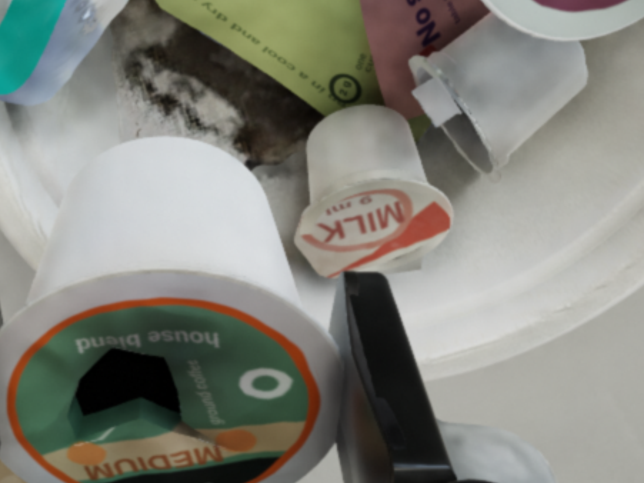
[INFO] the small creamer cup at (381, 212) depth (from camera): 0.184 m.
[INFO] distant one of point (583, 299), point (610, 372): Point (610, 372).
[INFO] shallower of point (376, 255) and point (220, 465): Point (220, 465).
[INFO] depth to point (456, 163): 0.217 m.
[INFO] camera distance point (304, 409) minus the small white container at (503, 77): -0.056 m.
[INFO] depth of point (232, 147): 0.212 m.
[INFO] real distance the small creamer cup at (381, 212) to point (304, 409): 0.073 m.
